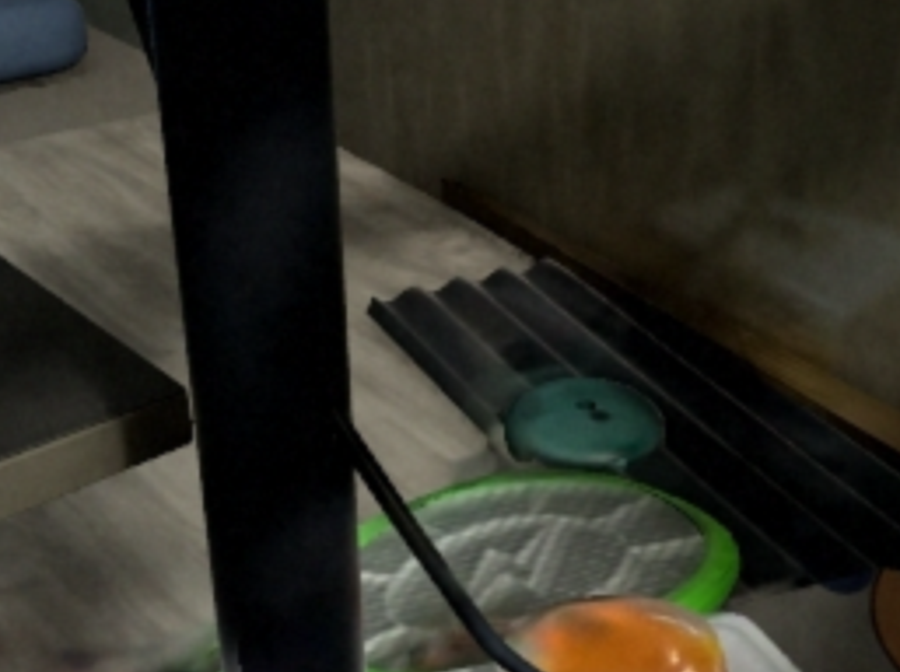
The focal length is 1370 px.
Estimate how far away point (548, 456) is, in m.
0.774
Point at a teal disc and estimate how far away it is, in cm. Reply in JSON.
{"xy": [569, 418], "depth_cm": 78.9}
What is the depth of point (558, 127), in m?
0.977
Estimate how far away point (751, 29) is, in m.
0.808
